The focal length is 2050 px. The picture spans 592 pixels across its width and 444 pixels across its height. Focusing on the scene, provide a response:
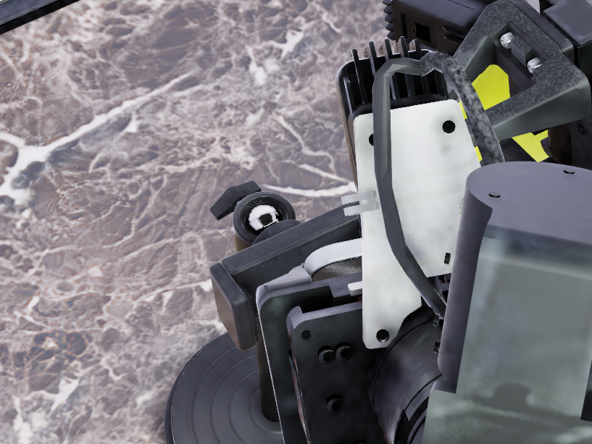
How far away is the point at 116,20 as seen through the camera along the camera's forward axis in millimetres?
1180

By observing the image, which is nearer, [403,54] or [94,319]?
[403,54]

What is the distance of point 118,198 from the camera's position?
3.658 ft

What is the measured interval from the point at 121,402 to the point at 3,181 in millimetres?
154

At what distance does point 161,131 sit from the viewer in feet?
3.73

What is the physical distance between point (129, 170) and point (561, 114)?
34.3 cm

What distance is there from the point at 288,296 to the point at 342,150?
0.42 meters

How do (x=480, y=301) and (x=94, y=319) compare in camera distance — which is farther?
(x=94, y=319)

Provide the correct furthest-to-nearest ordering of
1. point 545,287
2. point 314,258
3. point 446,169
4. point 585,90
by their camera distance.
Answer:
point 585,90 → point 314,258 → point 446,169 → point 545,287

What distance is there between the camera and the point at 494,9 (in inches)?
34.49

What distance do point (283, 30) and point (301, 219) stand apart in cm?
12.9

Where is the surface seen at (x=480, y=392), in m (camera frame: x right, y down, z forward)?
(0.052, 0.048, 0.576)

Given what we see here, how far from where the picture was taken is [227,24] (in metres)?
1.18

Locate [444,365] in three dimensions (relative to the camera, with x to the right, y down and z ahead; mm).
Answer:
(44, 43, 607)

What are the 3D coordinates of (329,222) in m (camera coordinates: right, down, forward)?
(0.014, 0.000, 0.848)

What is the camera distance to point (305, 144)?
113.0 cm

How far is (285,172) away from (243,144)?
0.03m

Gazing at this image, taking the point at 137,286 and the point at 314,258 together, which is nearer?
the point at 314,258

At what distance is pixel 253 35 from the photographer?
1.17 m

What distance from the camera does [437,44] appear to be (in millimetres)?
946

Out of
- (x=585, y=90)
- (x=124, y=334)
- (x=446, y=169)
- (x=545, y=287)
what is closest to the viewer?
(x=545, y=287)

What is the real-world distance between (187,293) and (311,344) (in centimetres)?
39.4

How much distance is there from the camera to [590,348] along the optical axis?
56.4cm
